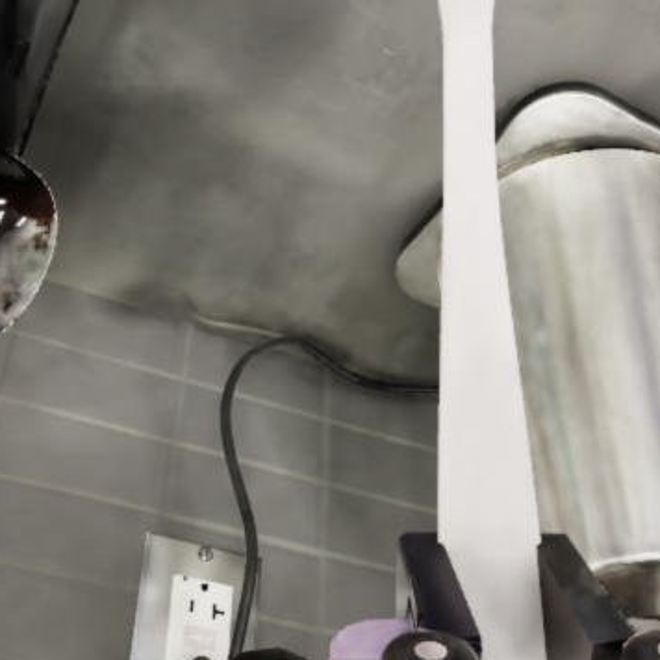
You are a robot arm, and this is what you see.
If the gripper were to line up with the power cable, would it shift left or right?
left
